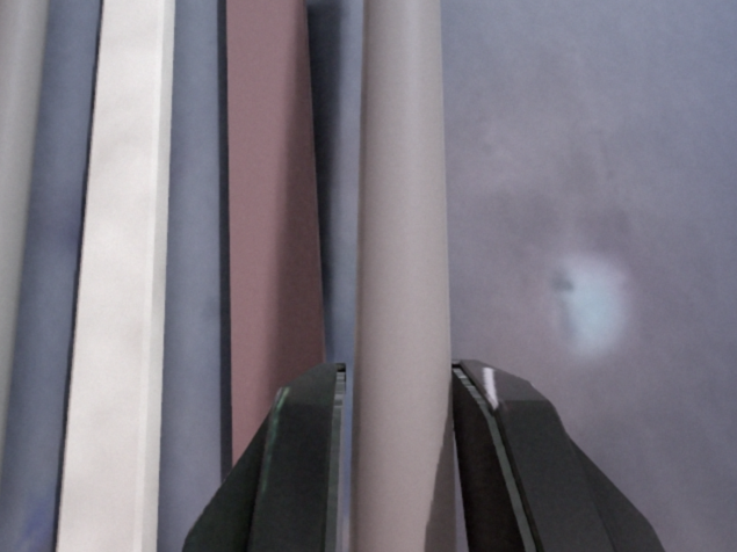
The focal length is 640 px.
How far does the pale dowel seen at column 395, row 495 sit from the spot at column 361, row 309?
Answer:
approximately 3.0 centimetres
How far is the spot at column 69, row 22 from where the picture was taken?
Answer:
approximately 21.3 centimetres
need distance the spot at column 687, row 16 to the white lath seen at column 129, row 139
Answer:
approximately 16.8 centimetres
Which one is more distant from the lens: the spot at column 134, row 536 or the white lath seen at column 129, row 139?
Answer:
the white lath seen at column 129, row 139
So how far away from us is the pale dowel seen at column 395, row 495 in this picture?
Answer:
approximately 9.0 centimetres
